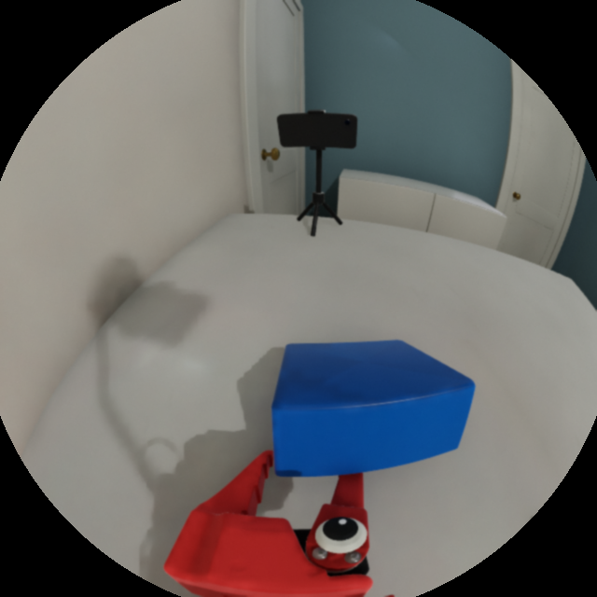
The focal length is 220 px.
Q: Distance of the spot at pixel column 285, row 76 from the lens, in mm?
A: 689
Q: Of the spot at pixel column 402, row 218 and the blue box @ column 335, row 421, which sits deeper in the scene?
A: spot at pixel column 402, row 218
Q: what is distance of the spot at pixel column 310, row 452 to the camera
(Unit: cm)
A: 8.5
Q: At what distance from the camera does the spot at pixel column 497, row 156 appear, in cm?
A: 85.9
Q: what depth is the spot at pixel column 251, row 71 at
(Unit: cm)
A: 42.0
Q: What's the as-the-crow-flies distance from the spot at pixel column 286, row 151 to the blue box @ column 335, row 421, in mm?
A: 1157
